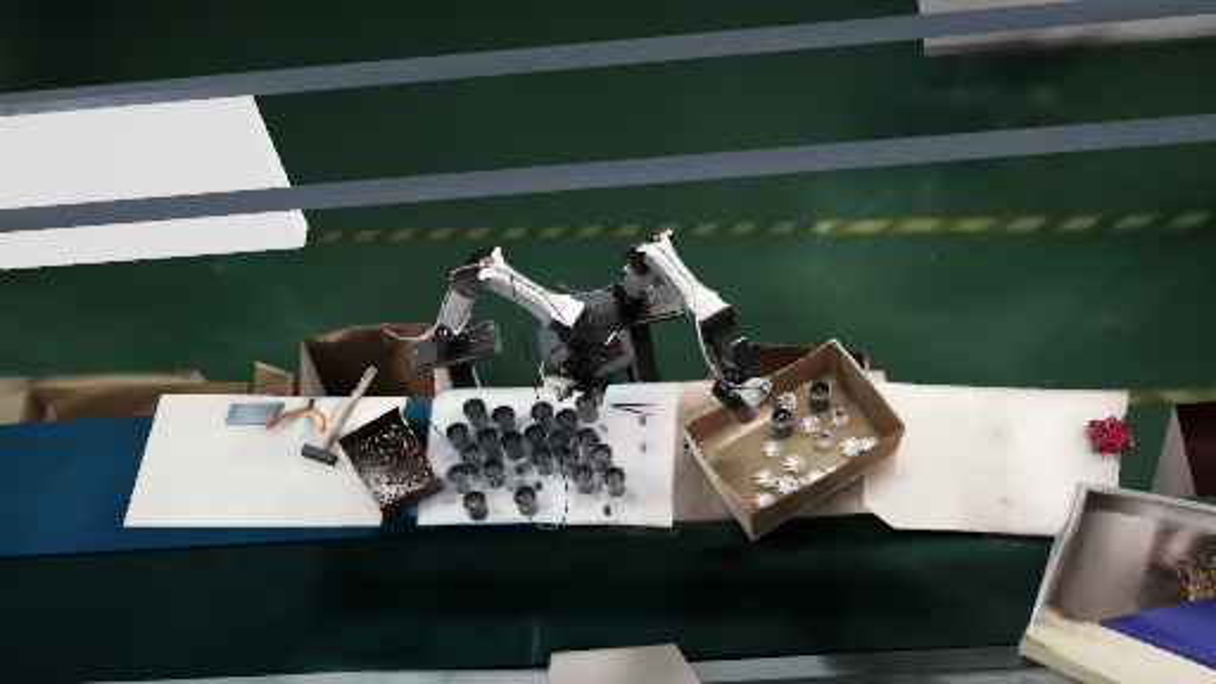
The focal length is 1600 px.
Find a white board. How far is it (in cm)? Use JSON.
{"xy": [1027, 480], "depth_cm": 357.8}
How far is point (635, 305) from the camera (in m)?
3.921
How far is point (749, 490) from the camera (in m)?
3.650
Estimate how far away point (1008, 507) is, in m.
3.545
